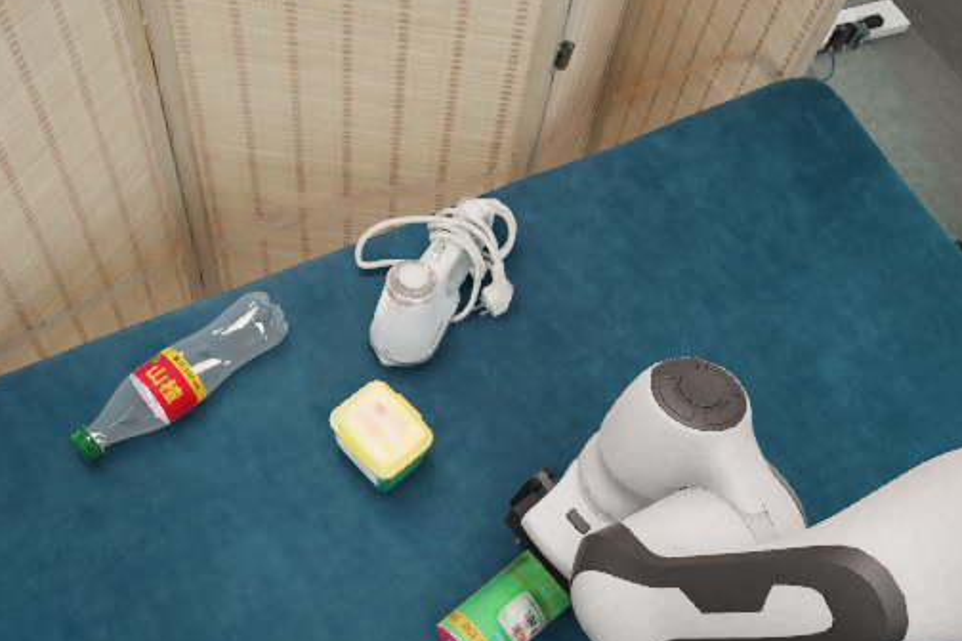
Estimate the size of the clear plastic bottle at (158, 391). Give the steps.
Real size ≈ 22.4 cm
Endpoints: (89, 441), (278, 306)
Apparent size = √((278 − 89)² + (441 − 306)²) = 232 px
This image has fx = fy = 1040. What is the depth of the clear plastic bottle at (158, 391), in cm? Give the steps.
Depth = focal length × real size ÷ apparent size = 1040 × 22.4 ÷ 232 = 100.4 cm
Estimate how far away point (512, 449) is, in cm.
108.6
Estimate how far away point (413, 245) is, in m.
1.190
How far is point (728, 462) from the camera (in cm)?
71.1
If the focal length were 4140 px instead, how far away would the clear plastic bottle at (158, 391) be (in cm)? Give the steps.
Depth = focal length × real size ÷ apparent size = 4140 × 22.4 ÷ 232 = 399.7 cm
